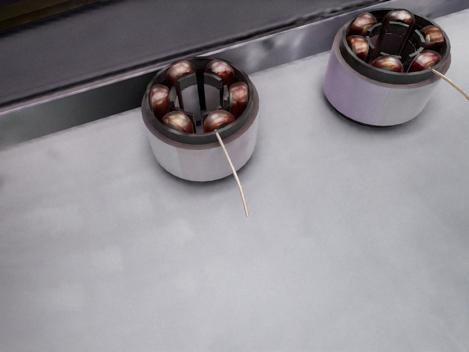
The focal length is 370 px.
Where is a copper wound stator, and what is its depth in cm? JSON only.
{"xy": [385, 90], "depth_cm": 11.1}
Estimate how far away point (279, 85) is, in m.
0.141
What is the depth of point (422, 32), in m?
0.116
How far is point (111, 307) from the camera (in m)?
0.101
